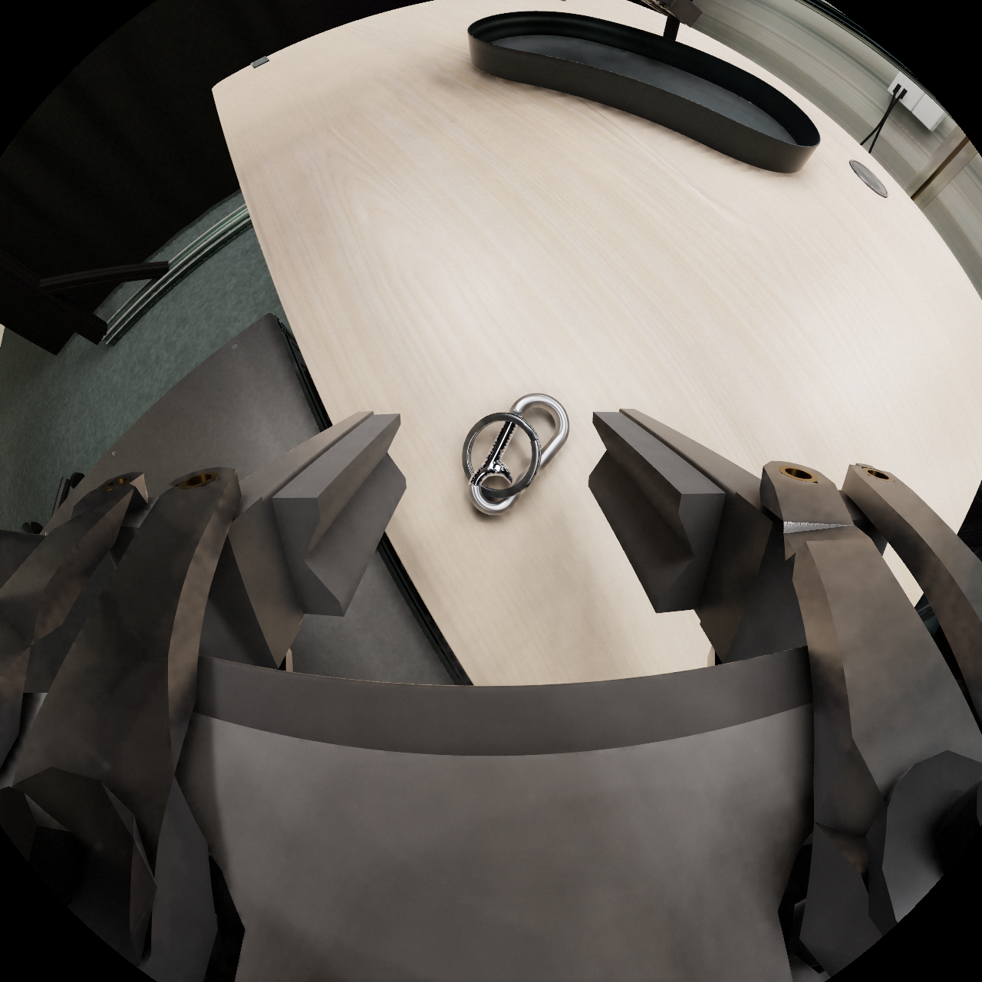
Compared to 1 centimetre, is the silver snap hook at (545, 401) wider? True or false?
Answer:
True
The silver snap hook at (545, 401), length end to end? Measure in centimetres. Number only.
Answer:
4.6
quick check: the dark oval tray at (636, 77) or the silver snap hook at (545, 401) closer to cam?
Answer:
silver snap hook
